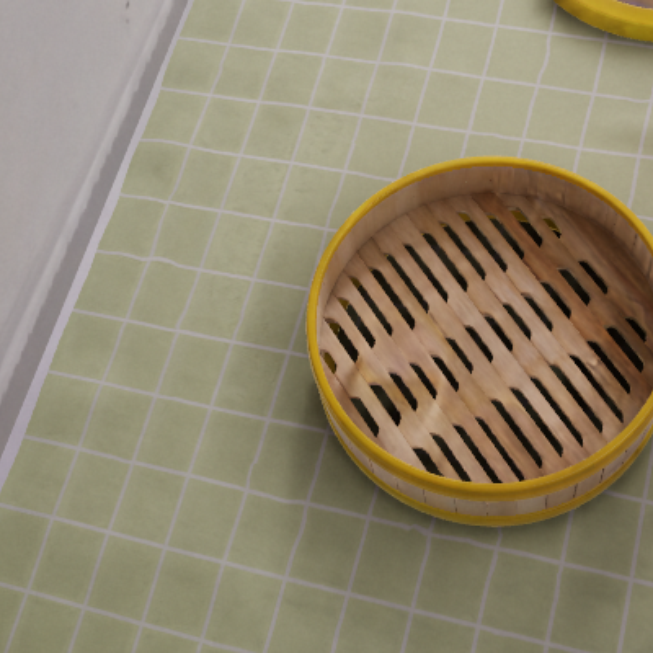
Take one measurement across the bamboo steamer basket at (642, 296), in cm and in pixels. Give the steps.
True size ≈ 23.0 cm
Opposite edges: (493, 156), (493, 527)
Apparent size = 527 − 156 = 371 px
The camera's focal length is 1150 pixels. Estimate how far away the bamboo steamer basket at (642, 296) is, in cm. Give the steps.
Depth = focal length × true size ÷ apparent size = 1150 × 23.0 ÷ 371 = 71.3 cm
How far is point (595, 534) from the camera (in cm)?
67.4
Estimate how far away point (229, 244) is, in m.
0.795
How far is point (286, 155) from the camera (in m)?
0.818
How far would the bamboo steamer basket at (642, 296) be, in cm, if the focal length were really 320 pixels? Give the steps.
Depth = focal length × true size ÷ apparent size = 320 × 23.0 ÷ 371 = 19.8 cm
